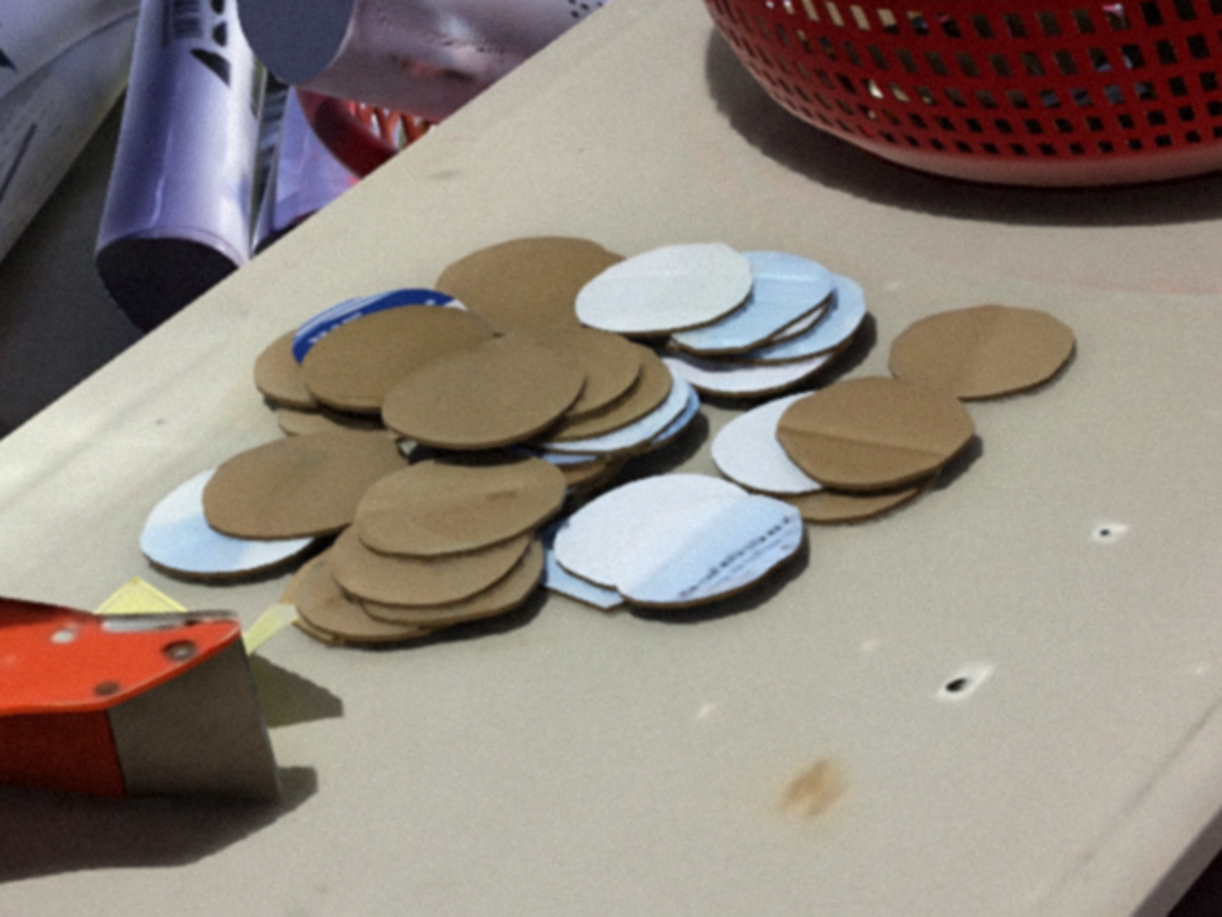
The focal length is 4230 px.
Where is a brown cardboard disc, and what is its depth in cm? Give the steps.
Pixel: (860, 449)
Edge pixels: (775, 432), (974, 432)
Size in pixels = 974 - 775 = 199 px
Actual size ≈ 5.3 cm
Depth = focal length × actual size / size in pixels = 4230 × 5.3 / 199 = 112.7 cm
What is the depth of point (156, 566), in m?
1.131
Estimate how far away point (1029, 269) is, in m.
1.206
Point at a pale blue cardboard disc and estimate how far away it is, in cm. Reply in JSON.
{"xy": [845, 313], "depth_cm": 117.7}
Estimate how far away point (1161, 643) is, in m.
1.026
